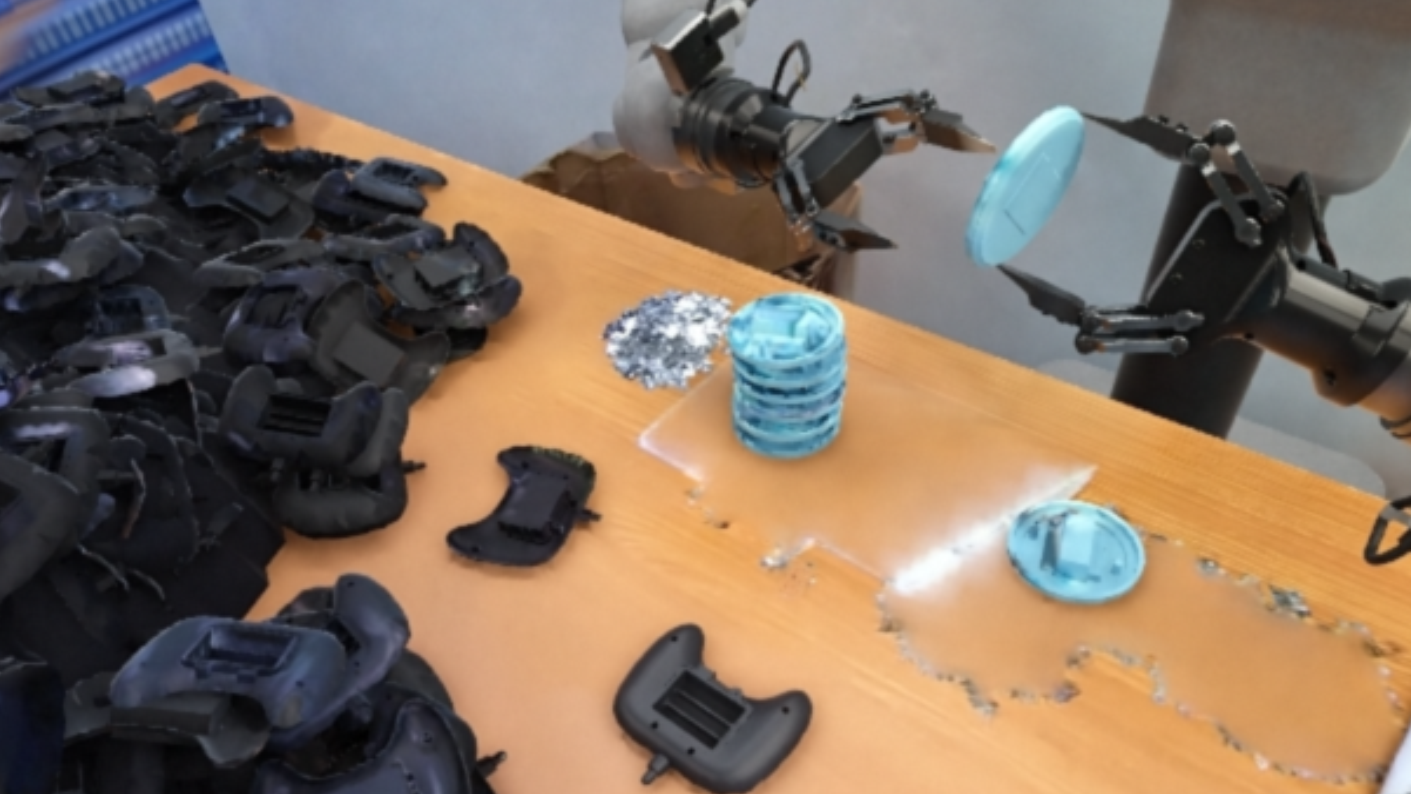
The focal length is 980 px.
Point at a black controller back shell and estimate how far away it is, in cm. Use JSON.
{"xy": [752, 736], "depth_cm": 61.7}
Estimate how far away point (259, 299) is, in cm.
90.8
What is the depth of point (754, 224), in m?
1.59
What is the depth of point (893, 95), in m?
0.66
